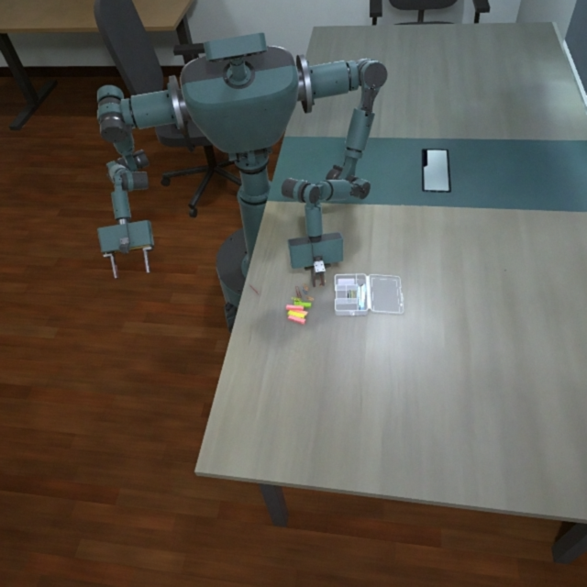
### The clear plastic compartment box located at <381, 287> or the flat grey rectangle located at <436, 179>, which one's closer?
(A) the flat grey rectangle
(B) the clear plastic compartment box
(B)

### In three-dimensional space, how far apart are the spot at <527, 173> and the flat grey rectangle located at <436, 179>?
(A) 74 cm
(B) 22 cm
(C) 49 cm
(D) 32 cm
(D)

### If I'm looking through this camera, how far away is the spot at <504, 39>?
(A) 252 cm
(B) 998 cm
(C) 1985 cm
(D) 501 cm
(A)

### Give me the range from the camera to the spot at <158, 404>.
(A) 225 cm
(B) 1052 cm
(C) 376 cm
(D) 629 cm
(A)

### Please tell me the depth of the spot at <93, 384> as seen from the camera.
(A) 234 cm
(B) 111 cm
(A)

### Guess how far the spot at <127, 188> is from the lens.
(A) 160 cm
(B) 73 cm
(A)

